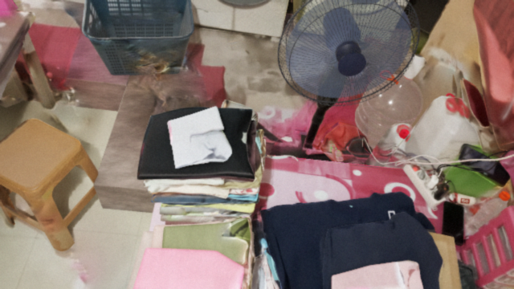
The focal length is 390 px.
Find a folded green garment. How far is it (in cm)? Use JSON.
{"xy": [191, 237], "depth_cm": 103.7}
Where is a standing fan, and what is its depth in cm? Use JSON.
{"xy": [346, 46], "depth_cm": 123.3}
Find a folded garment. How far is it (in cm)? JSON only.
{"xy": [192, 138], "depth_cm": 107.5}
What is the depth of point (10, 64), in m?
1.68
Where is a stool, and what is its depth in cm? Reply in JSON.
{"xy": [33, 141], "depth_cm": 158.2}
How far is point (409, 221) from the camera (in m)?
1.35
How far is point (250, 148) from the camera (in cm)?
113.2
